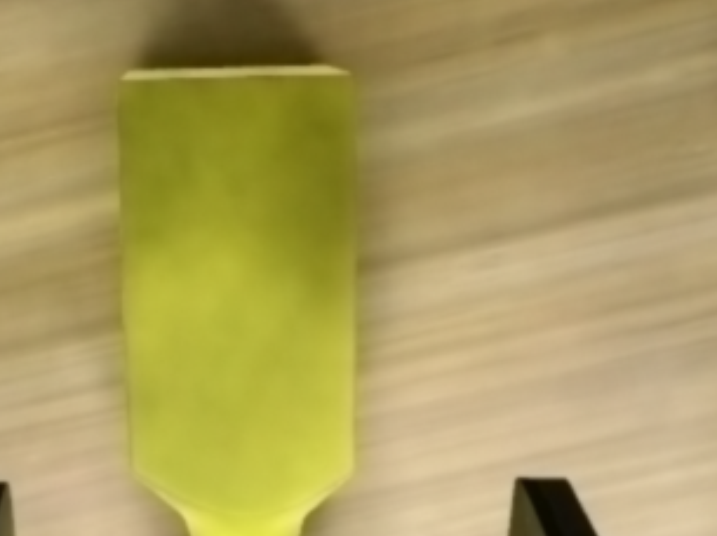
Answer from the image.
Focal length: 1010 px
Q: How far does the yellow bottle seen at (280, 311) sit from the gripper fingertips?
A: About 4.9 centimeters.
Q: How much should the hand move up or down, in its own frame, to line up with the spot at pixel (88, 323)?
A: 1.6 centimeters down.
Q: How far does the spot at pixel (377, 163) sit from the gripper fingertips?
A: About 10.4 centimeters.
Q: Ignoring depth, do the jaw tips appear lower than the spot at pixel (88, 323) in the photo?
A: Yes.
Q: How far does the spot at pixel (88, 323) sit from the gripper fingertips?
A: About 9.8 centimeters.
